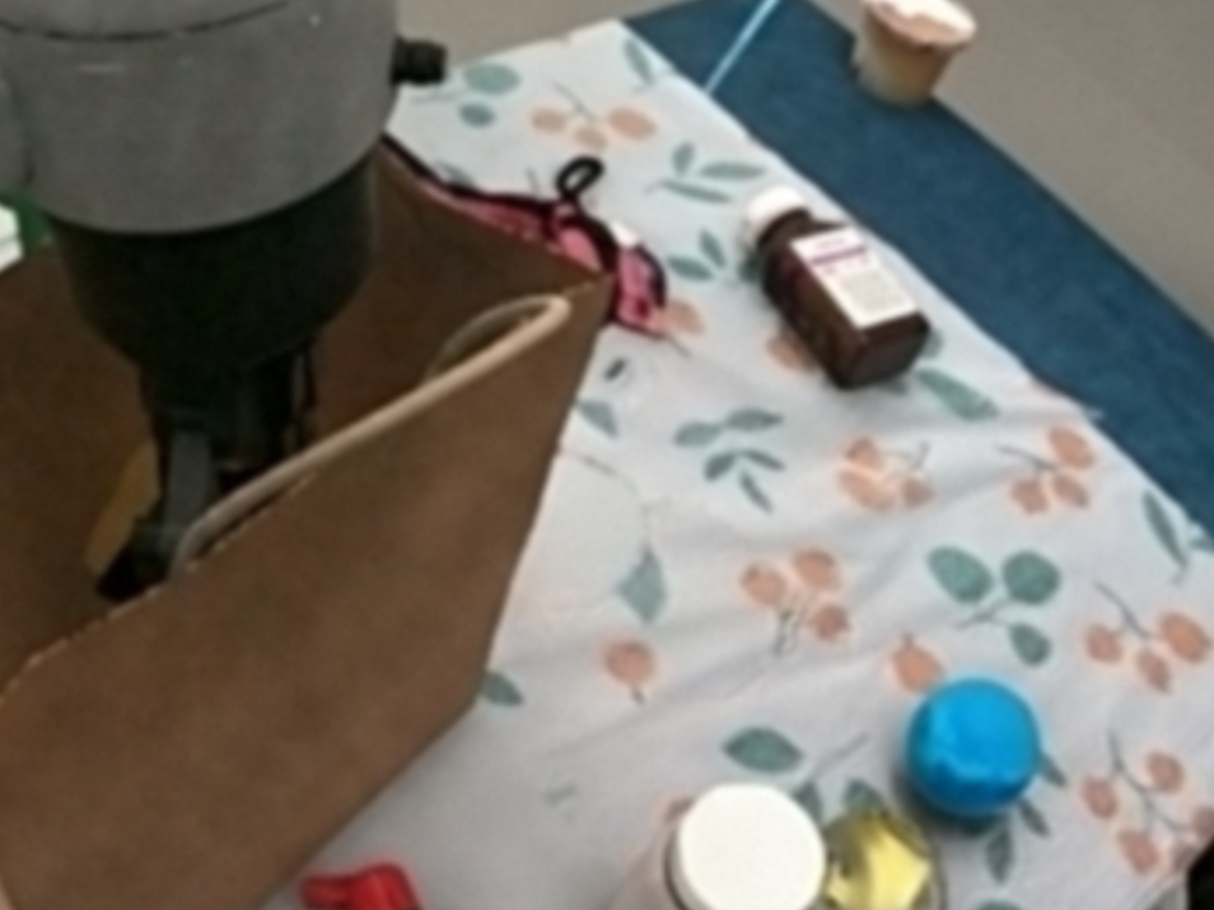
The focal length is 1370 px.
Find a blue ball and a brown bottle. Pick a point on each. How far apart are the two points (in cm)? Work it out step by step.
Blue ball: at (967, 743), depth ≈ 54.0 cm
Brown bottle: at (841, 330), depth ≈ 67.3 cm
Gap in the image plane ≈ 19.3 cm
Depth gap = 67.3 - 54.0 = 13.3 cm
Straight-line distance = √(gap in the image plane² + depth gap²) = √(19.3² + 13.3²) = 23.4 cm
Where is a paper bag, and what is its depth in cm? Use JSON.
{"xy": [239, 750], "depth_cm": 37.1}
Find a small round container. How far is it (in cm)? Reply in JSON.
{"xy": [858, 901], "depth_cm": 52.1}
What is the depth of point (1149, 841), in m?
0.592
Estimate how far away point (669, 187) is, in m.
0.762
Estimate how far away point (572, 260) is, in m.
0.354
